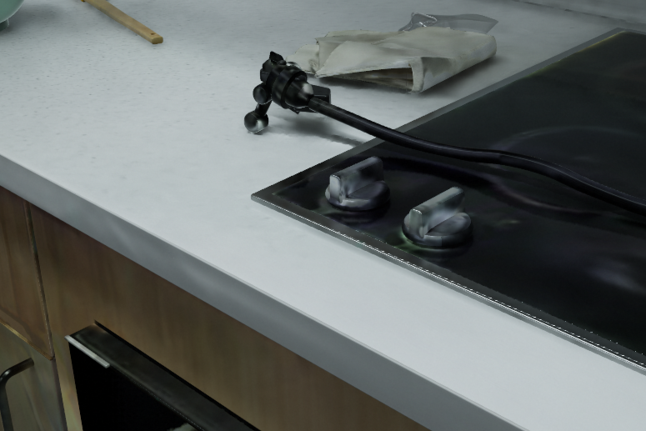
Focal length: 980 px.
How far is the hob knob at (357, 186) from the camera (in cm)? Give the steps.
Real size ≈ 3.1 cm
Edges: (348, 166), (367, 209)
Size in pixels = sqrt((367 - 348)^2 + (209 - 166)^2) = 47 px
Depth = focal length * real size / size in pixels = 980 * 3.1 / 47 = 64.6 cm
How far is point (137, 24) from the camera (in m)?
1.05
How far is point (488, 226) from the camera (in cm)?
61.3
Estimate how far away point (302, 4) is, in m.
1.14
